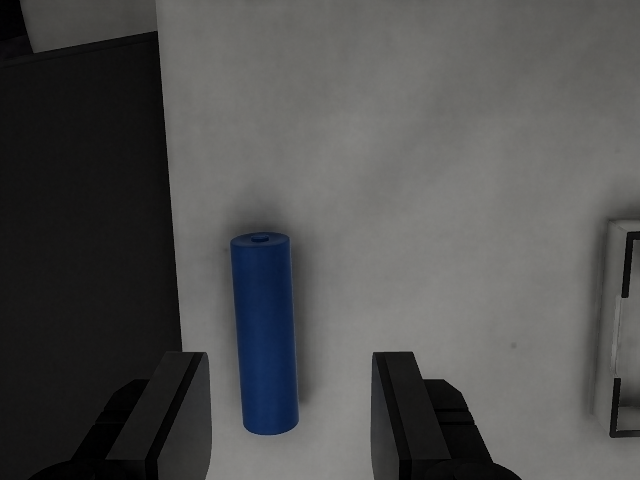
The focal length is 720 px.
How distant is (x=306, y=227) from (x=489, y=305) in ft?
0.172

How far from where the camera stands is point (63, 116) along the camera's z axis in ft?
0.594

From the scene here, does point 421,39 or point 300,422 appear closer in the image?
point 421,39

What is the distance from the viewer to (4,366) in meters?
0.198

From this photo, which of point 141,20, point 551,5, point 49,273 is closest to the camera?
point 551,5

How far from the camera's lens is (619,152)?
179 millimetres

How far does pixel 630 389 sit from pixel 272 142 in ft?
0.385

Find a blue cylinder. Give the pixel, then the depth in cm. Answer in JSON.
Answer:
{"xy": [264, 358], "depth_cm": 17.5}

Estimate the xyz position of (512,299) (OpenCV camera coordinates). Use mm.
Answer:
(51, 16, 188)

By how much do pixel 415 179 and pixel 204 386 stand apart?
0.082 m

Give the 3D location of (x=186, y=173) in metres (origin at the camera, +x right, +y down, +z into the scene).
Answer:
(-0.033, -0.017, 0.178)

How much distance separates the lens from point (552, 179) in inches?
7.10

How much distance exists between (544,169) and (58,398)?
5.71 inches

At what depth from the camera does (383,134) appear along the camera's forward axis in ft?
0.580

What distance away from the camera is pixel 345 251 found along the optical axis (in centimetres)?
18.4

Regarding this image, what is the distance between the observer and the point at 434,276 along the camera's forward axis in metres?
0.186

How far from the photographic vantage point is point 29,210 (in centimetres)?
18.7

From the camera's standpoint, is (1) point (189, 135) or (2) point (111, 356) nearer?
(1) point (189, 135)
